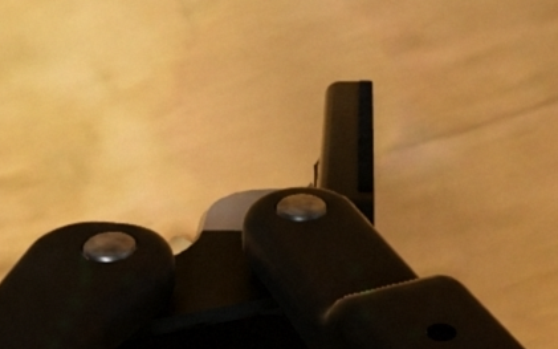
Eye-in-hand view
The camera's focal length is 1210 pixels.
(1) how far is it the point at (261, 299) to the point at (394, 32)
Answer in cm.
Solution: 13.9 cm
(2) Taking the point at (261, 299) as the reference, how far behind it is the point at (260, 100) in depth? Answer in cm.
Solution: 13.8 cm
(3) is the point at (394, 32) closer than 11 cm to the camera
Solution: nope
